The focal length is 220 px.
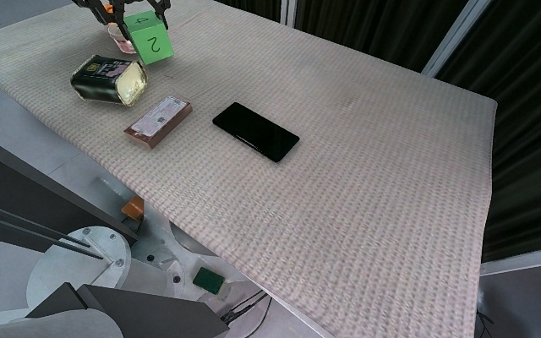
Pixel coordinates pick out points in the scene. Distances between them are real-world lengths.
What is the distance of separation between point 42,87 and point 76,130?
0.178 m

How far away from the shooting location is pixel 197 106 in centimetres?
46.7

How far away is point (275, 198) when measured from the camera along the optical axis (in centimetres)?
35.7

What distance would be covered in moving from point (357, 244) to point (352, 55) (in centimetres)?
50.3

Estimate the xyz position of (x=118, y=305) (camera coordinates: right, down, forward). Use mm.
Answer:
(-212, 191, 310)

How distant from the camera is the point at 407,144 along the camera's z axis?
42.8 cm

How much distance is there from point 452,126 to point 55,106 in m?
0.819

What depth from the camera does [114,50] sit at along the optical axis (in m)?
0.569

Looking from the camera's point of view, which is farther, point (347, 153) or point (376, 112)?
point (376, 112)

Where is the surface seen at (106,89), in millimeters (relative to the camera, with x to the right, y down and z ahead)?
(-308, -150, 416)

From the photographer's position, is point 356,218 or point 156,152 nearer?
point 356,218

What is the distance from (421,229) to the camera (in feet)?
1.106

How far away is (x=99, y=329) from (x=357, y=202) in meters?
0.367

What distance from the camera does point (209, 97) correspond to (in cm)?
48.3

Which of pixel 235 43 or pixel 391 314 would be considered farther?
pixel 235 43

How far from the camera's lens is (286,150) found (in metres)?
0.398

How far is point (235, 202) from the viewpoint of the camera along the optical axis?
0.351 metres
